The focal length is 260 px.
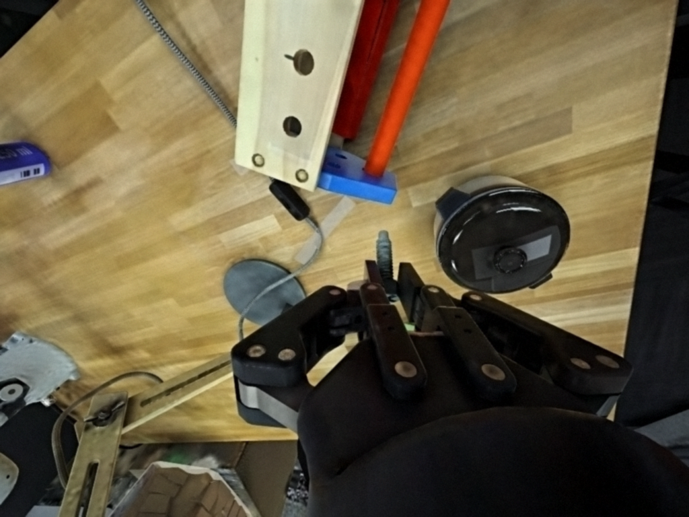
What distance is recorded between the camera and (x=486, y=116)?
0.276 meters

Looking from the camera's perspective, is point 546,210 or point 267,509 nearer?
point 546,210

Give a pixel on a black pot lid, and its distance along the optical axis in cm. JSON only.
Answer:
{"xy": [486, 260], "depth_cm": 27.4}

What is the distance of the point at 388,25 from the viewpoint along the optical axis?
0.242m

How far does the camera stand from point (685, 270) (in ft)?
3.529

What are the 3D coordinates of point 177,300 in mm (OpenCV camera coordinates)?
(-322, 81, 507)

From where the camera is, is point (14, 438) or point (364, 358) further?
point (14, 438)

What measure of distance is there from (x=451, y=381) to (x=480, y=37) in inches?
12.11

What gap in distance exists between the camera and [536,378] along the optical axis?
0.268ft

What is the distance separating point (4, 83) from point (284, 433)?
0.857 m

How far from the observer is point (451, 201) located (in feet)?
0.890

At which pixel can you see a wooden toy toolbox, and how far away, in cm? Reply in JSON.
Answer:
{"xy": [316, 73], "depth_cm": 17.7}

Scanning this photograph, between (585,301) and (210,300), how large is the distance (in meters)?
0.601

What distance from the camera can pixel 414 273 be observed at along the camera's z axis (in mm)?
154

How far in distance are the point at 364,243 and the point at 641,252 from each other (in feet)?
4.456

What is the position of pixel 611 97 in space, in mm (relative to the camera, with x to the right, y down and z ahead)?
(255, -154, 252)

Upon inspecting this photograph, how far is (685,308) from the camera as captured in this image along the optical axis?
1.164 metres

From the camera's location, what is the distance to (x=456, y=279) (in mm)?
297

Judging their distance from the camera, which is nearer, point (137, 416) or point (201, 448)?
point (137, 416)

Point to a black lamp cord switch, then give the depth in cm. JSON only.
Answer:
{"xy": [282, 187], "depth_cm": 33.4}
